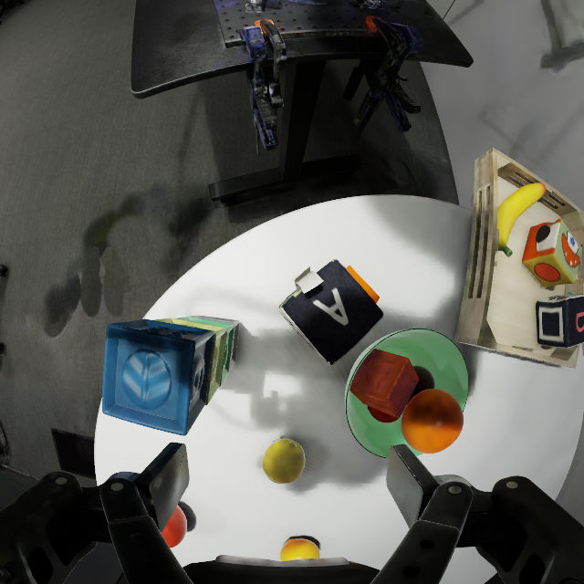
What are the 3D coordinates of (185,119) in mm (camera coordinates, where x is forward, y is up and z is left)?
(1121, 791, 486)

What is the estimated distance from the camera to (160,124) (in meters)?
1.111

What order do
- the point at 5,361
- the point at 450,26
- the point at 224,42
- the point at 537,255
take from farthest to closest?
1. the point at 5,361
2. the point at 450,26
3. the point at 537,255
4. the point at 224,42

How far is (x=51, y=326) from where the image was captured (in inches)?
40.26

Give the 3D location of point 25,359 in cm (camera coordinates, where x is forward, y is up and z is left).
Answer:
(99.8, -33.2, 132.0)

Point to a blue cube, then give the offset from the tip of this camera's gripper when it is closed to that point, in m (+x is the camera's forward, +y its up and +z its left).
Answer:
(160, 361), offset (0.023, 0.037, 0.068)

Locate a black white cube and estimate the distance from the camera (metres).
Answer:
(319, 306), 0.282 metres

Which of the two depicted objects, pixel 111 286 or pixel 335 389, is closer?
pixel 335 389

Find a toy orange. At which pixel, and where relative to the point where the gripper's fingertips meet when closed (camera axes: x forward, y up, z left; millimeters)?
(430,428), offset (128, -61, -140)

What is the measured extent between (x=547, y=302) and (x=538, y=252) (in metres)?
0.086

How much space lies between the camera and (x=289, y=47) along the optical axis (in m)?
0.326

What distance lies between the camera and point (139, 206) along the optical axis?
108.4 centimetres

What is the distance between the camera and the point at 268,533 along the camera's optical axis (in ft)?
1.123

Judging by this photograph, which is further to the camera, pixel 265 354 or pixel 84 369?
pixel 84 369

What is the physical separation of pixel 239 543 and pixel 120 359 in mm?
410

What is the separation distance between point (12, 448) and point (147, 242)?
1.492 meters

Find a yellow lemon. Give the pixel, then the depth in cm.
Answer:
(276,465), 30.0 cm

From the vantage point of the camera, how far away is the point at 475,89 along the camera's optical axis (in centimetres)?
86.6

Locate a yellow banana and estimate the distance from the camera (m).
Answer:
(510,205), 0.353 m

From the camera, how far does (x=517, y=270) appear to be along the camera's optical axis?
0.384m

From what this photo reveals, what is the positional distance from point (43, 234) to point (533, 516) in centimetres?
164.7

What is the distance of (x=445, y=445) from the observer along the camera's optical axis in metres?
0.246
